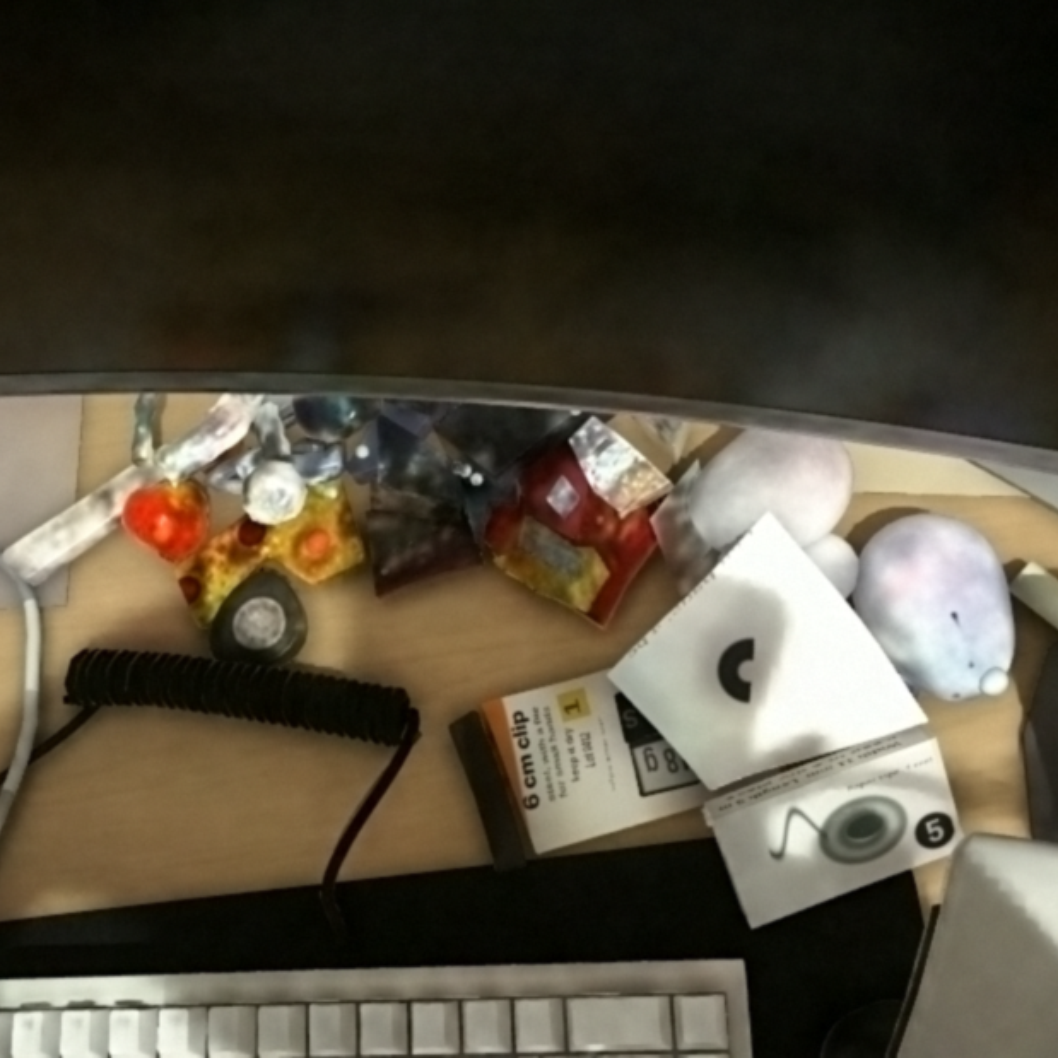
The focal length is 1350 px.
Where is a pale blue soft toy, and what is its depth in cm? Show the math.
Position in the image: (905, 599)
Endpoints: (914, 514), (952, 700)
Size in pixels = √((952 - 914)² + (700 - 514)²) = 190 px
Physical size ≈ 7.4 cm
Distance = focal length · physical size / size in pixels = 1350 · 7.4 / 190 = 52.6 cm
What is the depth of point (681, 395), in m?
0.490
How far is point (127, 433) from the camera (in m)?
0.655
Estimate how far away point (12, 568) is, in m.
0.622
